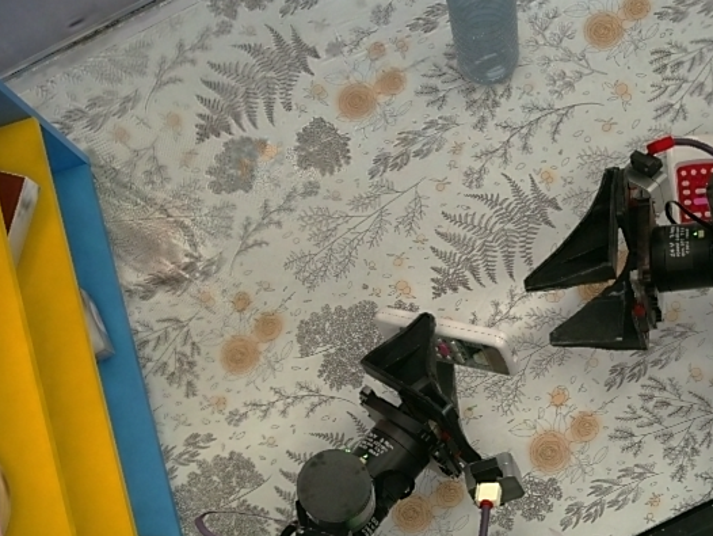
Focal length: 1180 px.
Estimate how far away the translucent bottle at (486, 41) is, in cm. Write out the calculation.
Real size ≈ 6.1 cm
Edges: (454, 43), (517, 40)
Size in the image = sqrt((517 - 454)^2 + (43 - 40)^2) = 63 px
Depth = focal length * real size / size in the image = 1180 * 6.1 / 63 = 114.3 cm
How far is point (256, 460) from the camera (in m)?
1.174
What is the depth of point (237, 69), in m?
1.232
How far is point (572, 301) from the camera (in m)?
1.164
